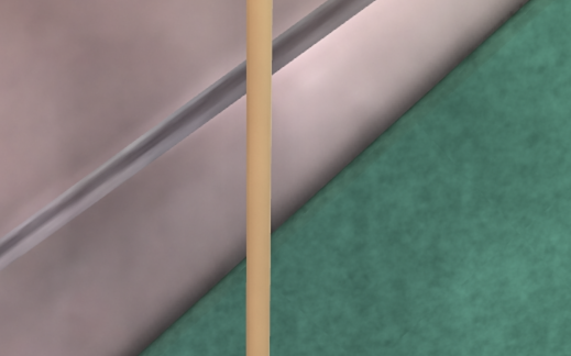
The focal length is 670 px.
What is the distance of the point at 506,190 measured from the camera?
146 millimetres

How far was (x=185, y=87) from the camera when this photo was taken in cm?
14.2

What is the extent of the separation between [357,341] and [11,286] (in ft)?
0.259

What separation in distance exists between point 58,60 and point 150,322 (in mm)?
62

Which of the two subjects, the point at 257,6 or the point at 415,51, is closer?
the point at 257,6

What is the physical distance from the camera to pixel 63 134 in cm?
14.3

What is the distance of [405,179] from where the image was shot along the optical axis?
14.4 cm

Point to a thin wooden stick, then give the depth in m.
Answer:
(260, 293), 0.082 m

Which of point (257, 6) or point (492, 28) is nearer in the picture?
point (257, 6)

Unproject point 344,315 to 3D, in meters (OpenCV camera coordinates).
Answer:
(0.013, 0.031, 0.151)

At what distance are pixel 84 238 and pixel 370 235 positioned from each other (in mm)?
63

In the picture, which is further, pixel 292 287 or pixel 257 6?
pixel 292 287

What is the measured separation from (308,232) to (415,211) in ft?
0.078

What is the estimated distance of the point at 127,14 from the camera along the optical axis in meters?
0.140

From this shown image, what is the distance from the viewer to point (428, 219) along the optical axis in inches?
5.78

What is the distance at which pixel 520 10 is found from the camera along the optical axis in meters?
0.138

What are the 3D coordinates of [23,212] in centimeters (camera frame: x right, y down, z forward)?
(-5.7, 0.8, 14.6)

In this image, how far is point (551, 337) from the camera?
0.518ft
